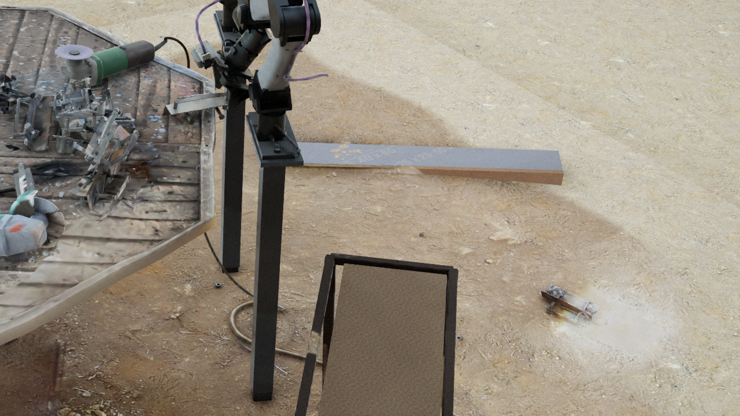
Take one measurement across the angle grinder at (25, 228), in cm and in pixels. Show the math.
Actual span ≈ 9.6 cm
Opposite edges: (9, 212), (44, 247)
Span in the image = √((44 − 9)² + (247 − 212)²) = 49 px
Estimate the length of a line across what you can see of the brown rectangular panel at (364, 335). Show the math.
Actual span ≈ 32.3 cm
Opposite edges: (310, 334), (455, 339)
Span in the image = √((455 − 310)² + (339 − 334)²) = 145 px
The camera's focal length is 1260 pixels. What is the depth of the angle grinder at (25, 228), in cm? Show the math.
Depth = focal length × actual span / span in the image = 1260 × 9.6 / 49 = 246.9 cm
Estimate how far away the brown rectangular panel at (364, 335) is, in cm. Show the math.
Depth = focal length × actual span / span in the image = 1260 × 32.3 / 145 = 280.7 cm
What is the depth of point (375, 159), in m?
4.38
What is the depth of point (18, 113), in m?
2.82
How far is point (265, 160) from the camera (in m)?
2.79
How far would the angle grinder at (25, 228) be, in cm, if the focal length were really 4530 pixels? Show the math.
Depth = focal length × actual span / span in the image = 4530 × 9.6 / 49 = 887.5 cm
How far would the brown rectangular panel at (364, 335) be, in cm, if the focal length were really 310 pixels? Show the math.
Depth = focal length × actual span / span in the image = 310 × 32.3 / 145 = 69.1 cm
